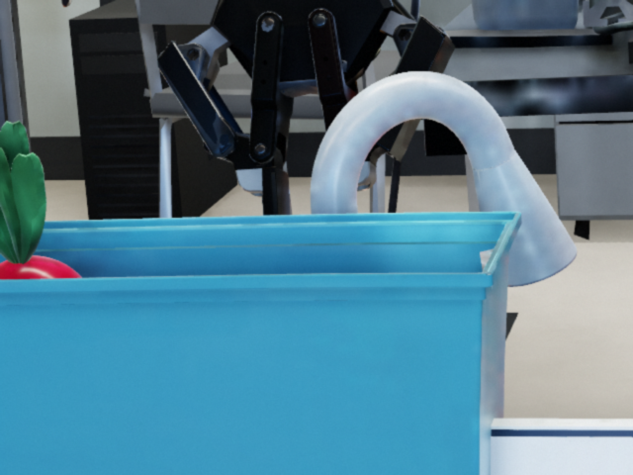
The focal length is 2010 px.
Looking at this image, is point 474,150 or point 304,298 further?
point 474,150

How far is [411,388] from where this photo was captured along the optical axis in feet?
2.376

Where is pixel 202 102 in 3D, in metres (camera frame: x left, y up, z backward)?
(0.052, 0.062, -0.920)

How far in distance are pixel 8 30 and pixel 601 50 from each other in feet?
3.792

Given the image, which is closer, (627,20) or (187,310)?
(187,310)

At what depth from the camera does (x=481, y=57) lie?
122.6cm

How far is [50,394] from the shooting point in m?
0.759

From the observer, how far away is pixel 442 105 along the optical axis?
841 millimetres

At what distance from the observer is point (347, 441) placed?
73.7 centimetres

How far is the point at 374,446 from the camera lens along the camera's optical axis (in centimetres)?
73.5

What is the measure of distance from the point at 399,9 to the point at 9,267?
56.4cm

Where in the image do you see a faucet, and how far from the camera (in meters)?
[403, 94], 0.832 meters

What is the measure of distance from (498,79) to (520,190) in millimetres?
285

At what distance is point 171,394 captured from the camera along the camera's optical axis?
0.748m

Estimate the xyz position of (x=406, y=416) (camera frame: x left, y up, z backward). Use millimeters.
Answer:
(-33, -65, -728)

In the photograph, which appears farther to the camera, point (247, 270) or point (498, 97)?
point (498, 97)

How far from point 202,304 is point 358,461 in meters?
0.081

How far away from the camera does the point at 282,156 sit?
0.930m
